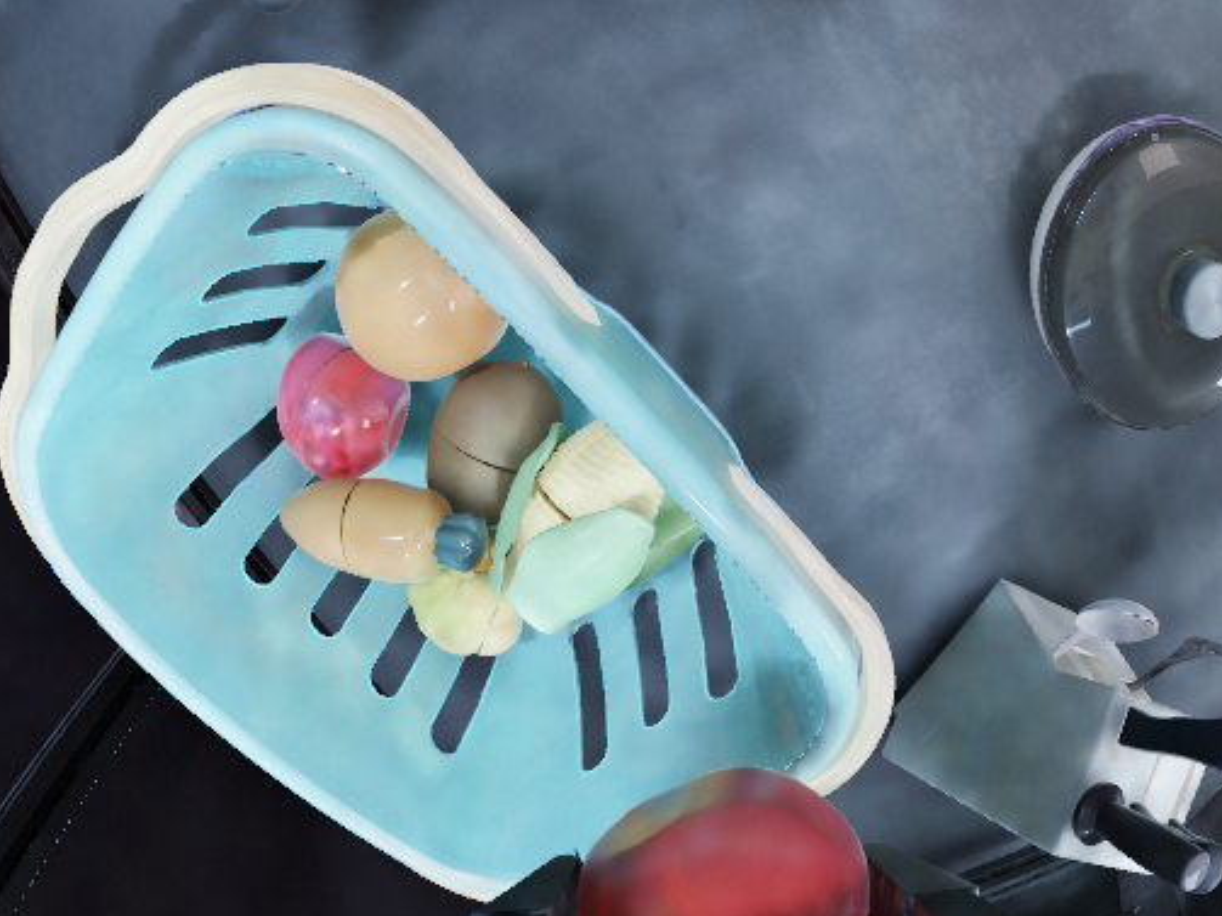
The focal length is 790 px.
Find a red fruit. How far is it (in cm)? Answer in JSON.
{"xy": [700, 912], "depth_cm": 11.4}
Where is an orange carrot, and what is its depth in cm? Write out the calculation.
Location: (397, 511)
Endpoints: (373, 577), (393, 481)
Apparent size = sqrt((393 - 373)^2 + (577 - 481)^2) = 98 px
Real size ≈ 3.4 cm
Depth = focal length * real size / apparent size = 790 * 3.4 / 98 = 27.4 cm
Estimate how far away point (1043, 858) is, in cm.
42.6
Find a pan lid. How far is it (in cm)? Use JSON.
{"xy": [1211, 232], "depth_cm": 21.4}
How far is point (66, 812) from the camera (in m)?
0.197
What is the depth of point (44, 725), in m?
0.224
